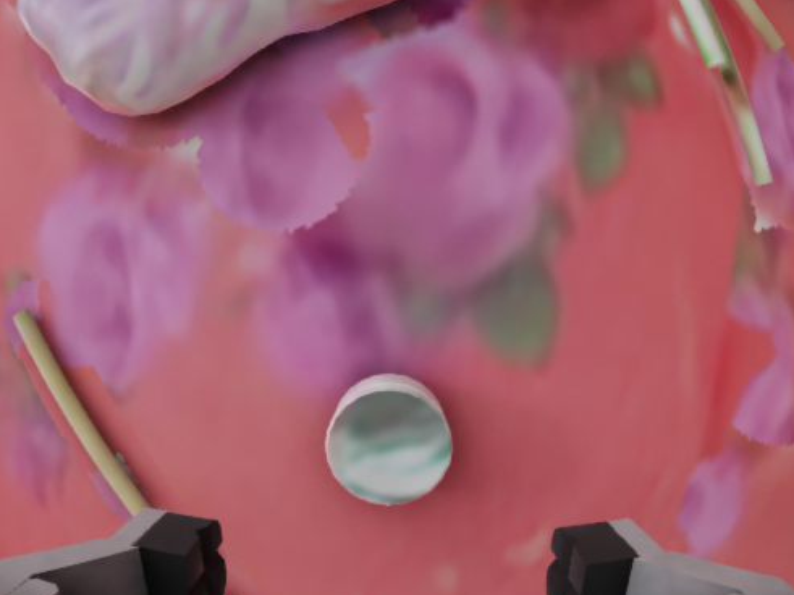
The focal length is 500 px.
Q: Determine whether the short white cylinder at x=398, y=424 is narrower than 2 cm.
A: No.
Q: Find the real distance, not the image one, between the short white cylinder at x=398, y=424 and the long thin stick at x=115, y=472. In cm, please. A rough figure will do.
A: About 12 cm.
